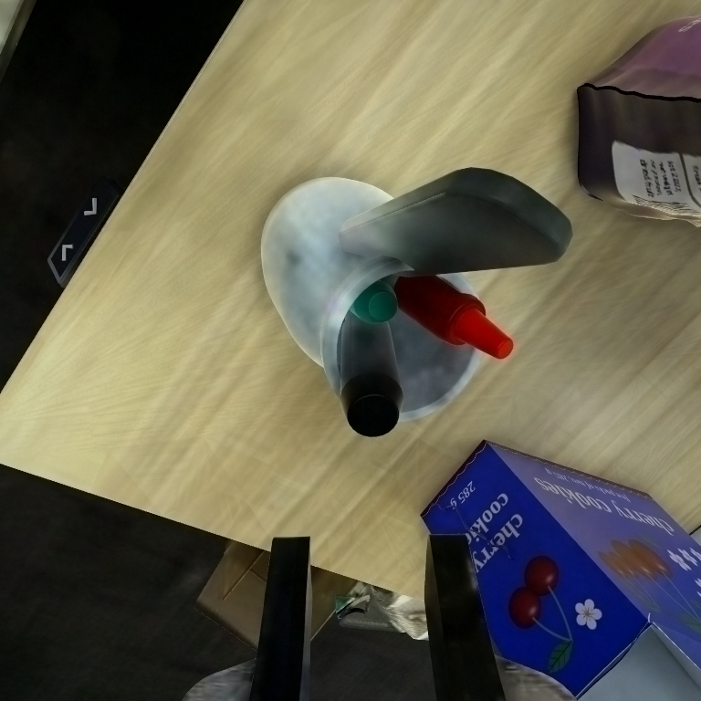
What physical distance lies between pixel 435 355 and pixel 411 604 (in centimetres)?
108.3

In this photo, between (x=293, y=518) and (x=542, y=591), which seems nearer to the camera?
(x=542, y=591)

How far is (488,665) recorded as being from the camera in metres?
0.077

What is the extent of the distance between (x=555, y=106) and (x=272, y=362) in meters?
0.177

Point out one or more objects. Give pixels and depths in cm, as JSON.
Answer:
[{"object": "marker", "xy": [379, 413], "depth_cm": 12.6}]

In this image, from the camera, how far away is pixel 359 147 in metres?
0.212

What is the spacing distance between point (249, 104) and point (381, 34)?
58mm

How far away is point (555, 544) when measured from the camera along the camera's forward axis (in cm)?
24.7

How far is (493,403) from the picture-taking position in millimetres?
302

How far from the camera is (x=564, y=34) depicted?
0.212m

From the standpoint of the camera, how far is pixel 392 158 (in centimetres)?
21.8

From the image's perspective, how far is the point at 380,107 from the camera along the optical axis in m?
0.207

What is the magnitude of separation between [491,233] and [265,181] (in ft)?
0.475

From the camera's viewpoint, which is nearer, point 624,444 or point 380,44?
point 380,44

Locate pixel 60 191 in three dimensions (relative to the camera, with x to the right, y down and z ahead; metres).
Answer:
(-0.544, -0.299, 0.941)

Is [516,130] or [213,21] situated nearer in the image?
[516,130]

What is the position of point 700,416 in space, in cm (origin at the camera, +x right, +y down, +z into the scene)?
(25.2, 4.8, 36.2)

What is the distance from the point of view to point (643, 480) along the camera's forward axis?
38.1 centimetres
